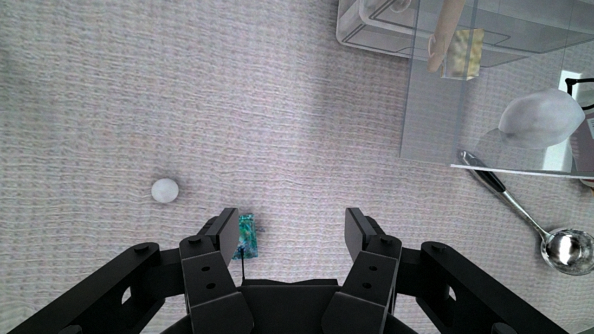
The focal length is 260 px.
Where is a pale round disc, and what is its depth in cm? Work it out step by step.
Location: (165, 192)
Endpoints: (164, 178), (164, 202)
Apparent size = 202 − 178 = 24 px
True size ≈ 2.4 cm
Depth = focal length × true size / apparent size = 260 × 2.4 / 24 = 26.0 cm
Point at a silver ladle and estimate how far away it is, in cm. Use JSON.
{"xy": [576, 243], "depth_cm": 40.7}
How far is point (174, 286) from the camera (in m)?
0.102
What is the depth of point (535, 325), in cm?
6.5
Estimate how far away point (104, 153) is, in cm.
26.1
